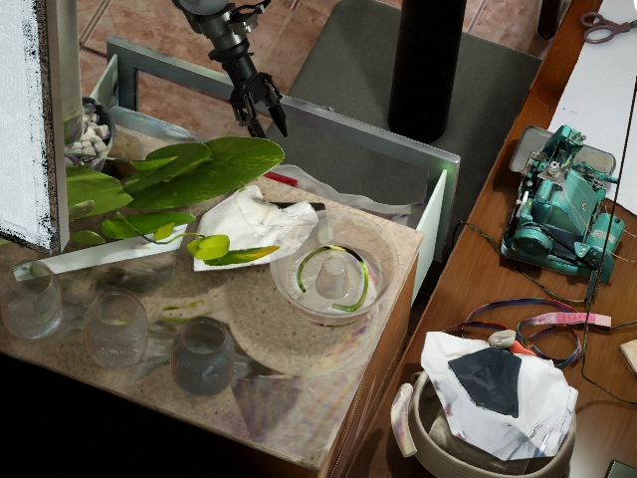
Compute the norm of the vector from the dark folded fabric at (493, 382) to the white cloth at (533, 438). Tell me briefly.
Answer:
Straight line: 0.12 meters.
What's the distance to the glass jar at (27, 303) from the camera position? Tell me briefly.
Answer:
Close to 4.09 meters.
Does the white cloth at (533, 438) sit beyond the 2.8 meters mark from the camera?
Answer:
Yes.
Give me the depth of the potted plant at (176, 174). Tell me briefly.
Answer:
Approximately 4.26 meters.
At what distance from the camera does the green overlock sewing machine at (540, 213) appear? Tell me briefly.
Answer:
About 4.43 meters.
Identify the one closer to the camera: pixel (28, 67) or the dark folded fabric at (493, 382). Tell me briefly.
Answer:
That would be pixel (28, 67).
